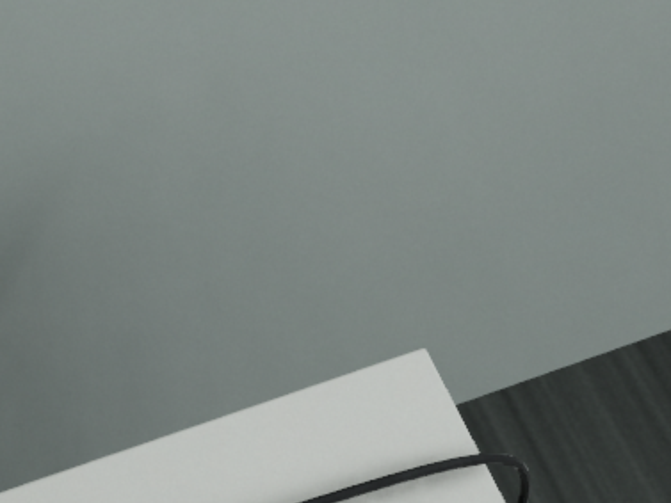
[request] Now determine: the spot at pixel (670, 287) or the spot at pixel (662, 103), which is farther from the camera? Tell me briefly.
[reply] The spot at pixel (670, 287), I'd say.
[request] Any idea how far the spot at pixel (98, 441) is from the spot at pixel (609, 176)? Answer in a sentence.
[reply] That's roughly 0.47 m.
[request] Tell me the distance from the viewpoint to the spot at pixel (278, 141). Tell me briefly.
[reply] Estimated at 1.24 m.
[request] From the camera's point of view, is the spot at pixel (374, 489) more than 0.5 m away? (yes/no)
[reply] yes
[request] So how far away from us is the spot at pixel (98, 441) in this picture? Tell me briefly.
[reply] Somewhere near 1.46 m.
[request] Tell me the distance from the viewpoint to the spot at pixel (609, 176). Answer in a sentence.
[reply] I'd say 1.45 m.
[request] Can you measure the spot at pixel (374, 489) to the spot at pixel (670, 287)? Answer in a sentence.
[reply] It's about 0.88 m.
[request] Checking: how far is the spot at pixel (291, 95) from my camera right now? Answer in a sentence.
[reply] It's about 1.20 m away.
